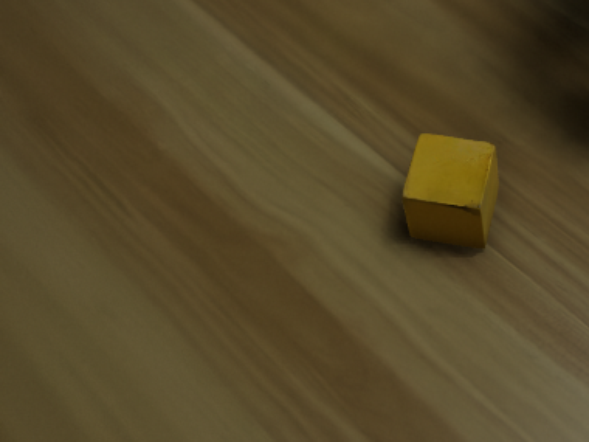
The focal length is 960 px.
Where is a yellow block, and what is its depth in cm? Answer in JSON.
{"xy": [433, 208], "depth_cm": 45.5}
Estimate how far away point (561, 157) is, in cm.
50.1
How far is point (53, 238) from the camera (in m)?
0.516
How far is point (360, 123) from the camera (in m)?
0.530
